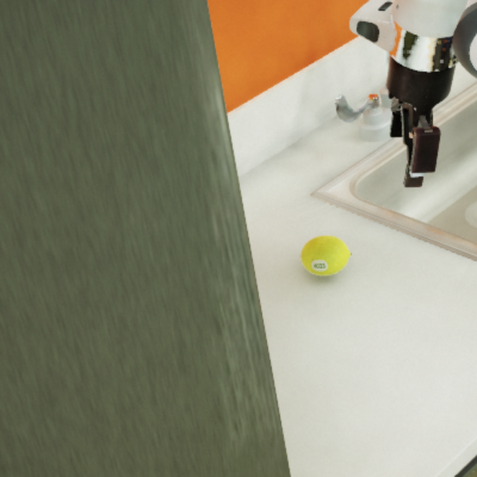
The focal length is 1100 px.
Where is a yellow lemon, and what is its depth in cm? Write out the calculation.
Location: (335, 256)
Edges: (308, 271), (340, 239)
Apparent size = √((340 − 308)² + (271 − 239)²) = 45 px
Real size ≈ 5.7 cm
Distance = focal length × real size / apparent size = 1100 × 5.7 / 45 = 139.3 cm
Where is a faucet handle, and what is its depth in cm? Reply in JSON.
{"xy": [344, 109], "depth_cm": 161.4}
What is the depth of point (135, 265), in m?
0.706
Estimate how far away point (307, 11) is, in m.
1.676
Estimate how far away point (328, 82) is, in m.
1.747
